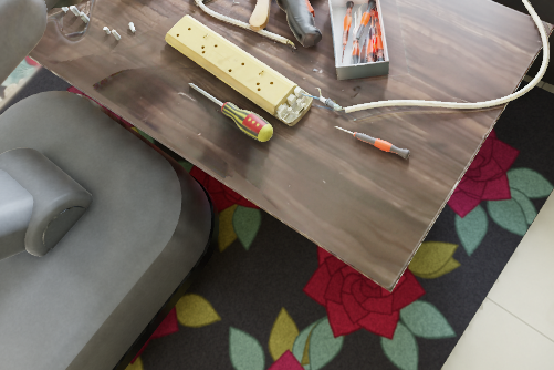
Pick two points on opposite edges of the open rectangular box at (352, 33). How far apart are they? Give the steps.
True span ≈ 9.3 cm
Endpoints: (332, 37), (384, 29)
Span in the image = √((384 - 332)² + (37 - 29)²) = 53 px
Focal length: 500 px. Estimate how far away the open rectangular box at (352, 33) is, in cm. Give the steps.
Depth = focal length · true span / span in the image = 500 · 9.3 / 53 = 87.7 cm
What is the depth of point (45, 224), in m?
0.94
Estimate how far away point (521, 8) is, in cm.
110.2
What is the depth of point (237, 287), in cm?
117.2
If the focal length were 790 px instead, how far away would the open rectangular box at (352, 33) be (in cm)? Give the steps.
Depth = focal length · true span / span in the image = 790 · 9.3 / 53 = 138.6 cm
